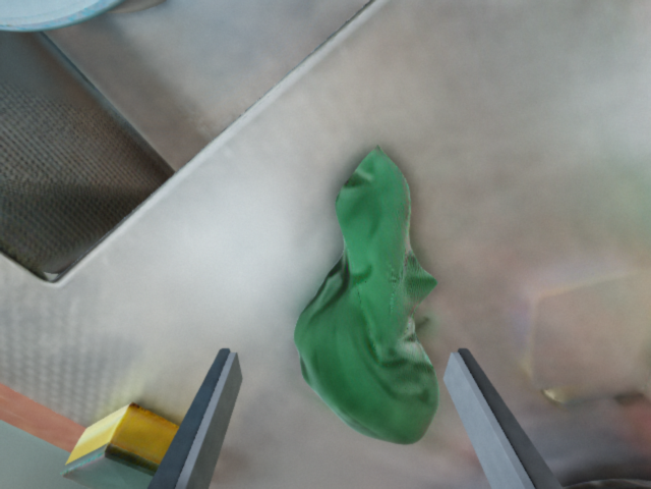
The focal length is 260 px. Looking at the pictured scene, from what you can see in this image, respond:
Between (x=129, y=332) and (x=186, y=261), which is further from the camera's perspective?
(x=129, y=332)

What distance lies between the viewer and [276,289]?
178 mm

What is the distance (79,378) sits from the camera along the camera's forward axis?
0.214 meters

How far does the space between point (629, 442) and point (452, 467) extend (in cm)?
17.5

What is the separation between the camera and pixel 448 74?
12.5 cm

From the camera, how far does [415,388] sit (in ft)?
0.474

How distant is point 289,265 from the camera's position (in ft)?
0.557

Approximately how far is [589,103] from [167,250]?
24.5 centimetres

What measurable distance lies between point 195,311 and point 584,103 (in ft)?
0.843

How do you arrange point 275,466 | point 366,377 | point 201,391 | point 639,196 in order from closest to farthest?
point 201,391 → point 366,377 → point 639,196 → point 275,466

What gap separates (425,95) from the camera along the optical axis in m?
0.129

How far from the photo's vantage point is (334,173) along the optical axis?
14.5 centimetres

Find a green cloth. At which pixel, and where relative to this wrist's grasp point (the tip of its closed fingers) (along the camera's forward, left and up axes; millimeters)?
(366, 325), offset (15, -12, 13)

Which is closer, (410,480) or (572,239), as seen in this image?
(572,239)

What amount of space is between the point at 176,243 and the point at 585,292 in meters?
0.276

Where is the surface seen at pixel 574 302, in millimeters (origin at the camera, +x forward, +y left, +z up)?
(185, -176, -41)

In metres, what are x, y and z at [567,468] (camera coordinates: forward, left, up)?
(0.283, -0.262, -0.242)

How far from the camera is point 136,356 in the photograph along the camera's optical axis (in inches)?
8.03
